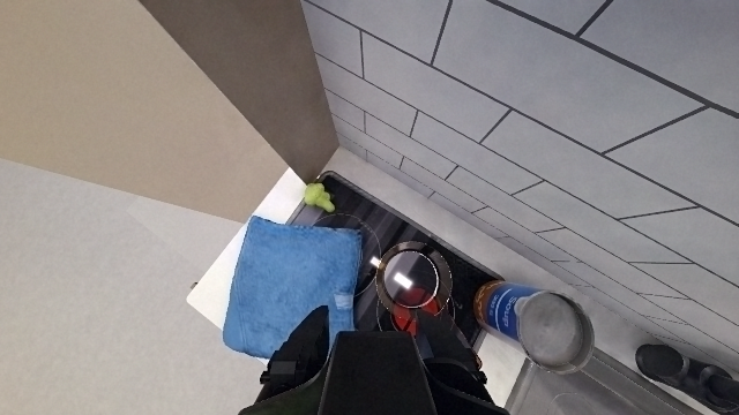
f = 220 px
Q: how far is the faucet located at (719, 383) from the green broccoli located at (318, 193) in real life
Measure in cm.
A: 42.4 cm
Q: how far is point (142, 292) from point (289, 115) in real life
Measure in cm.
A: 123.0 cm
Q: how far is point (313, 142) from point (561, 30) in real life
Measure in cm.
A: 21.1 cm
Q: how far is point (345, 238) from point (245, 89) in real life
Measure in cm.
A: 17.5 cm
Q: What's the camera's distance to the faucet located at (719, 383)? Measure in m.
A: 0.195 m
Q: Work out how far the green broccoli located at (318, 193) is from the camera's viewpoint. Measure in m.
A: 0.273 m
